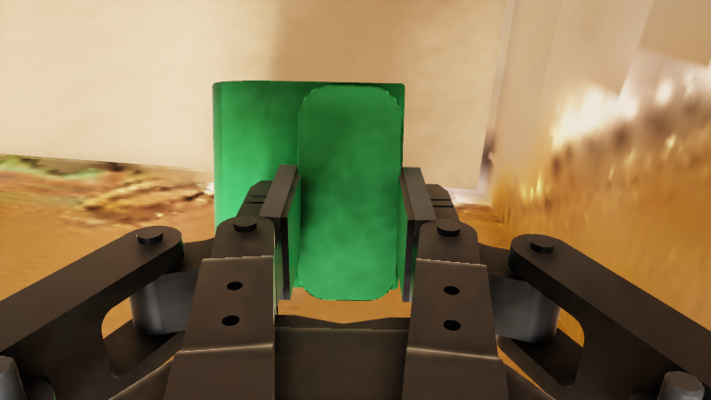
**Question:** Now find how far pixel (336, 36) is from pixel (674, 21). Answer in mm.
**Answer:** 168

**Question:** Camera-to-pixel (336, 36) range? Answer in mm.
**Answer:** 281

**Question:** Compute the depth of pixel (674, 21) in camera coordinates. Answer in mm.
**Answer:** 146

**Question:** Depth estimate for pixel (397, 328), please. Answer in mm.
**Answer:** 89

**Question:** Say the depth of pixel (439, 221). Answer in mm.
**Answer:** 117

**Question:** How far back from the lens is pixel (43, 331)? Answer in mm.
**Answer:** 85

**Question:** Which is nearer in depth, pixel (355, 44) or pixel (93, 261)?
**Answer:** pixel (93, 261)

**Question:** Report the point-to-point distance between pixel (93, 261) and pixel (355, 44). Answer in mm.
**Answer:** 208

